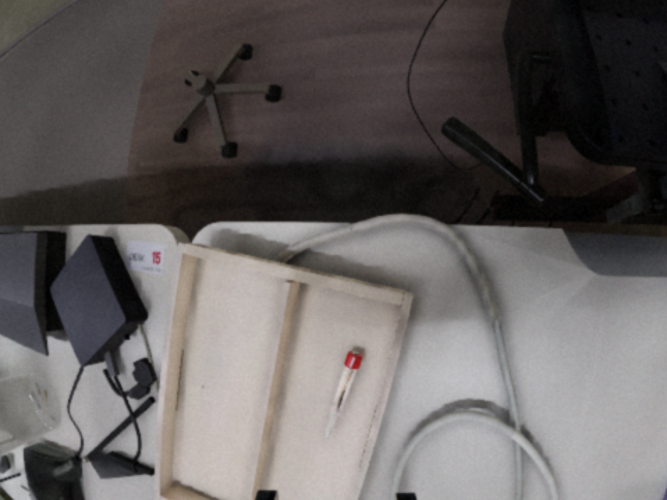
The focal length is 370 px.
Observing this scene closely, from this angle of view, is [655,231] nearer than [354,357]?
No

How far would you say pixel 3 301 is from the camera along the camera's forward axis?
347mm

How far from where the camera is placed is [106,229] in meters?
0.357

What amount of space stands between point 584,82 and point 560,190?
785mm

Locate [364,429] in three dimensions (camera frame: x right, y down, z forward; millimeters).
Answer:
(24, 145, 271)

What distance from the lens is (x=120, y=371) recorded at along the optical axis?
344mm

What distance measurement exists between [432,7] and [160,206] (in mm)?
1156

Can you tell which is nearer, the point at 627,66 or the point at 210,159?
the point at 627,66

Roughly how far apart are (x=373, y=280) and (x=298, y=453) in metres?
0.161

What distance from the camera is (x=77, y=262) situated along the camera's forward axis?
1.064 ft

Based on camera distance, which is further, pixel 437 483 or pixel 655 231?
pixel 655 231

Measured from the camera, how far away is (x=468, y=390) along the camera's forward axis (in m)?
0.254

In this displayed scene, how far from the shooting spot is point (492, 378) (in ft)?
0.821

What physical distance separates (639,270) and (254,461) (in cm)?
34.8

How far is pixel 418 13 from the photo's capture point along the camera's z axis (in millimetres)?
1001

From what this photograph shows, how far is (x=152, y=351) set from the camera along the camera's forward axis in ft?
1.088

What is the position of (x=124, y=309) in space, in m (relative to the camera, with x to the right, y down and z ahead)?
(-0.198, 0.056, 0.306)
